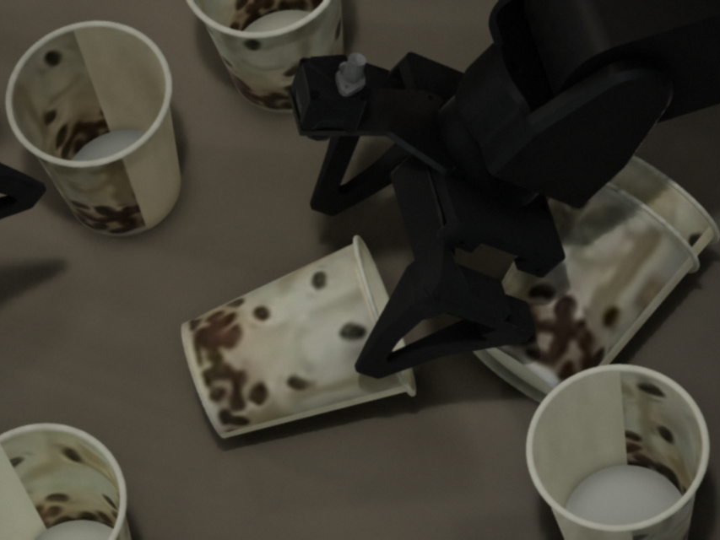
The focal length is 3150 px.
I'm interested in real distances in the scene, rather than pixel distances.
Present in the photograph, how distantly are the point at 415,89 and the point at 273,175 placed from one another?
0.171 m

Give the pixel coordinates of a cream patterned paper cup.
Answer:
(281, 333)

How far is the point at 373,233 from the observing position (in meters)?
1.512

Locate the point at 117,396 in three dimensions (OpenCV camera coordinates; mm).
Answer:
(-114, 60, 1488)

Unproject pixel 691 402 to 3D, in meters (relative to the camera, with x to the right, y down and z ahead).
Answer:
(0.142, 0.057, 1.352)

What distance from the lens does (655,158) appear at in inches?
59.56

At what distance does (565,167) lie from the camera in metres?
1.340

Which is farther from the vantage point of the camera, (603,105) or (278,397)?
(278,397)

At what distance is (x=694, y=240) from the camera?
143.5 cm

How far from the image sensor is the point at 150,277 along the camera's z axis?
1.516m

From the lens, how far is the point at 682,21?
130.1cm

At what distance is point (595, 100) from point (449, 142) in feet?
0.258

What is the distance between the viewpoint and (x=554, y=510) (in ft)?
4.473

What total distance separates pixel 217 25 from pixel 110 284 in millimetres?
141

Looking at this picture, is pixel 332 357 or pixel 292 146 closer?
pixel 332 357

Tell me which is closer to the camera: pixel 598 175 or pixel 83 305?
pixel 598 175

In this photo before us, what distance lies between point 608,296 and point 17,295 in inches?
11.63

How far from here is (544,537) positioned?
1.430 meters
